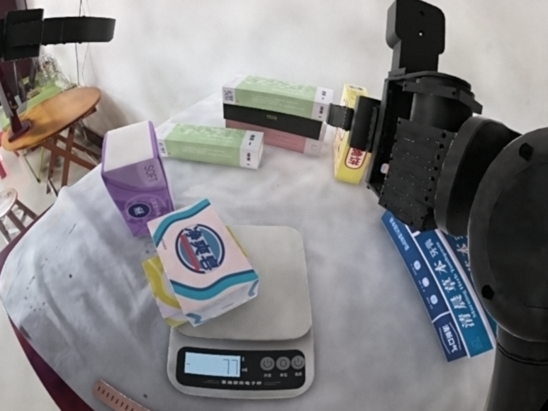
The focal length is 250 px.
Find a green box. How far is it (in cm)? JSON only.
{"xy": [230, 151], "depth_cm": 39.4}
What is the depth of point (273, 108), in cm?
40.0
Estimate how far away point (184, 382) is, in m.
0.182
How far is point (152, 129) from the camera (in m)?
0.283
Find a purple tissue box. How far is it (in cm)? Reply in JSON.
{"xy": [146, 186], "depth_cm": 25.7}
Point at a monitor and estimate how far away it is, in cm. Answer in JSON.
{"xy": [9, 98], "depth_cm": 70.5}
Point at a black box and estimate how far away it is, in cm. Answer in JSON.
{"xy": [313, 132], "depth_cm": 40.5}
